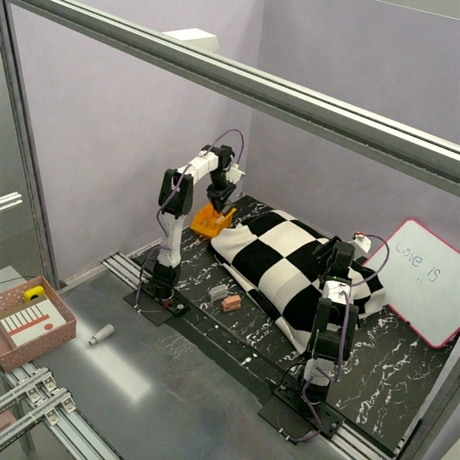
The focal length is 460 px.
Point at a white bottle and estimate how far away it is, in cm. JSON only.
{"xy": [106, 329], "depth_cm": 147.5}
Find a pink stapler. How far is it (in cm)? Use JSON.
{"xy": [225, 305], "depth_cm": 160.1}
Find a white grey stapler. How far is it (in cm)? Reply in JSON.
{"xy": [219, 290], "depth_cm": 164.1}
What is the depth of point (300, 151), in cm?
197.4
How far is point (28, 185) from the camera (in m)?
1.375
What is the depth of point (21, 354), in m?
1.344
